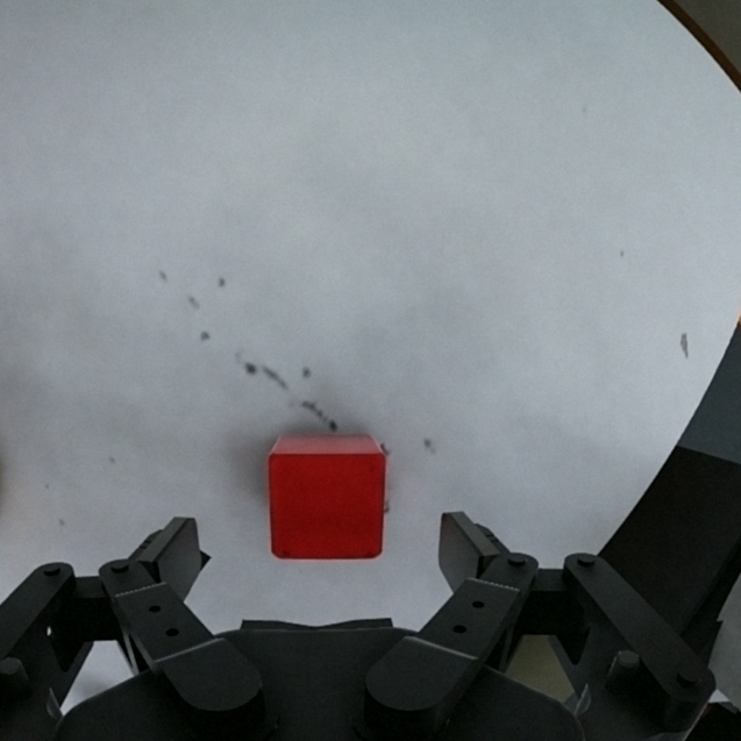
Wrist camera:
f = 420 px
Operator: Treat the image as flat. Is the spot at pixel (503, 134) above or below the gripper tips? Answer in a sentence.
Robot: In the image, the spot at pixel (503, 134) is above the gripper tips.
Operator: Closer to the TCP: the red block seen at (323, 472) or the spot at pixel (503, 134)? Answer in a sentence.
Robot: In the comparison of the red block seen at (323, 472) and the spot at pixel (503, 134), the gripper's nearest is the red block seen at (323, 472).
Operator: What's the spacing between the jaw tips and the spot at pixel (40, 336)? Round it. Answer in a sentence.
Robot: Measured at the fingertips, my distance to the spot at pixel (40, 336) is 20 cm.
